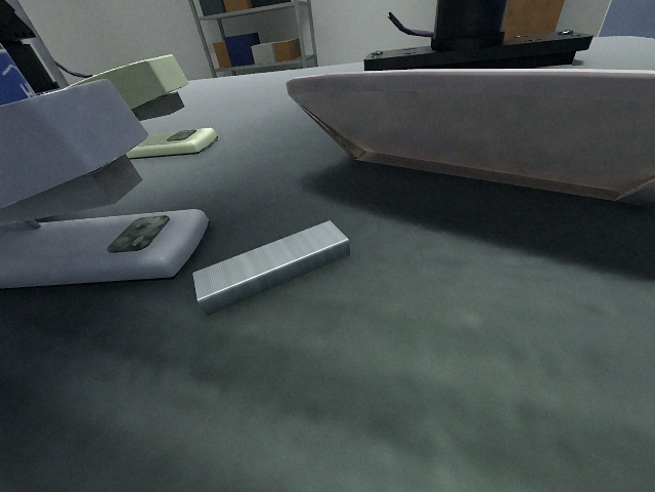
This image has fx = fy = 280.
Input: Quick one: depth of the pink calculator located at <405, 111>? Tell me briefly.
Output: Approximately 8.6 cm.
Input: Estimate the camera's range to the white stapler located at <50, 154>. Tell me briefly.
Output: About 6.4 cm.
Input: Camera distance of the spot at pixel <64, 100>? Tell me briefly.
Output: Roughly 6.3 cm from the viewpoint.
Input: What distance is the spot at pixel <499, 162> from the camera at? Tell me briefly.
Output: Looks like 10.4 cm.
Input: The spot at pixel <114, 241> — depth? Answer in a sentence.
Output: It's 9.2 cm away.
